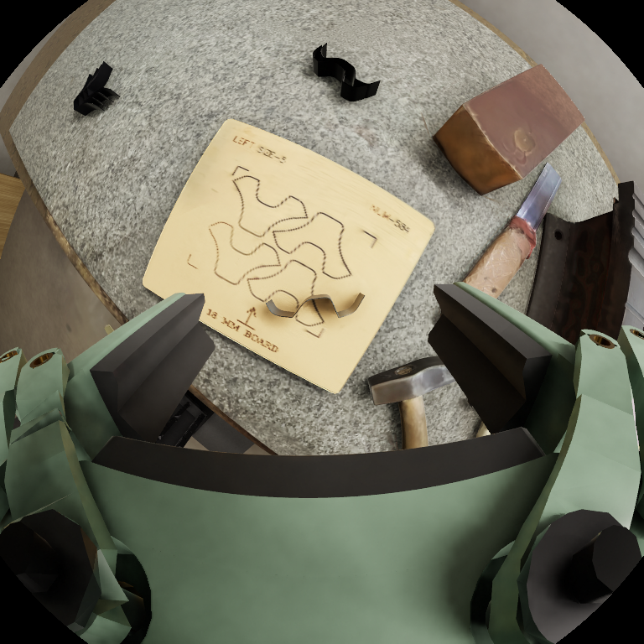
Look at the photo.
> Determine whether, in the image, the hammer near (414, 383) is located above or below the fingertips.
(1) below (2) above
(1) below
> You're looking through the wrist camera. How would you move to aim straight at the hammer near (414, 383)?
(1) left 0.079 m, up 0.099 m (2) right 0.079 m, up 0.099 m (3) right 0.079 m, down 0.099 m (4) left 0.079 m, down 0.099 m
(3) right 0.079 m, down 0.099 m
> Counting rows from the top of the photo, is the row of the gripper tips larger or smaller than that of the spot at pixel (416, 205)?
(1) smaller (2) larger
(2) larger
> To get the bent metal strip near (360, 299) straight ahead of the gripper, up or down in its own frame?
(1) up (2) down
(2) down
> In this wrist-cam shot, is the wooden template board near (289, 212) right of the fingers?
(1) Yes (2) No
(2) No
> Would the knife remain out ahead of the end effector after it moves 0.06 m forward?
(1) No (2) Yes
(2) Yes
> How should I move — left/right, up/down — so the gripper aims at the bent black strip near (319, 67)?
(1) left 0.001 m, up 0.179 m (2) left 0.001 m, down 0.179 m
(1) left 0.001 m, up 0.179 m
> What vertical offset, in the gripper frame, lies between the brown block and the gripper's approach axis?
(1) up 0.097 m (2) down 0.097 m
(1) up 0.097 m
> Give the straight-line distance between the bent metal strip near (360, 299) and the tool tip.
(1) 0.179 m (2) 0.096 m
(2) 0.096 m
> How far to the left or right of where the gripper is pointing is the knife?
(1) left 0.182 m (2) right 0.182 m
(2) right 0.182 m
